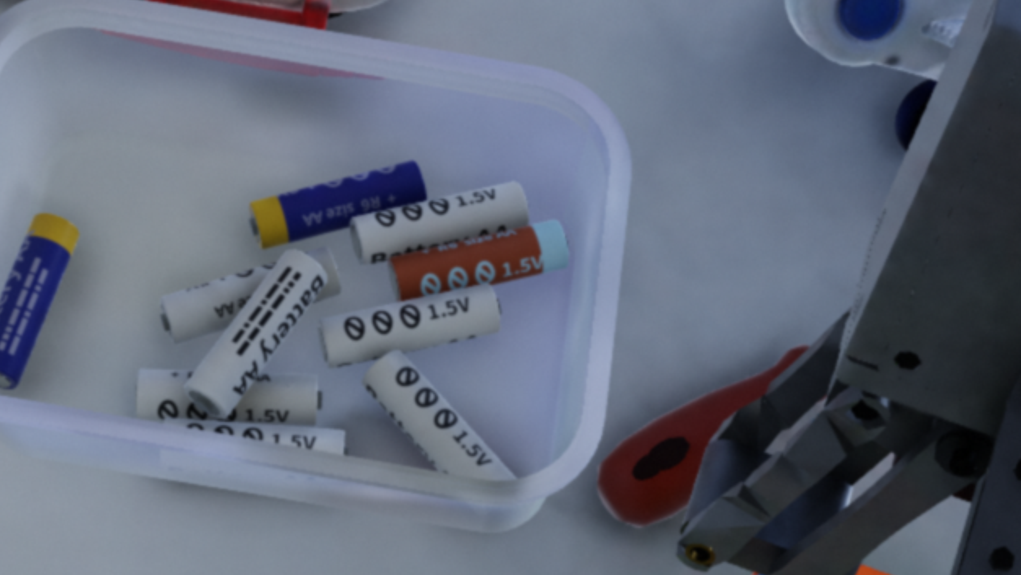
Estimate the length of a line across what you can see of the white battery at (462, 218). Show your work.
True size ≈ 5.1 cm
Edges: (351, 243), (527, 204)
Apparent size = √((527 − 351)² + (243 − 204)²) = 180 px
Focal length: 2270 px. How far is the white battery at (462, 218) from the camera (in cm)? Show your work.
Depth = focal length × true size ÷ apparent size = 2270 × 5.1 ÷ 180 = 64.3 cm
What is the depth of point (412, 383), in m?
0.609
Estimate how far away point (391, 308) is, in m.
0.620
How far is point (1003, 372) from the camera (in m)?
0.378
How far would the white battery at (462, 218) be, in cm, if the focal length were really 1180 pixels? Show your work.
Depth = focal length × true size ÷ apparent size = 1180 × 5.1 ÷ 180 = 33.4 cm
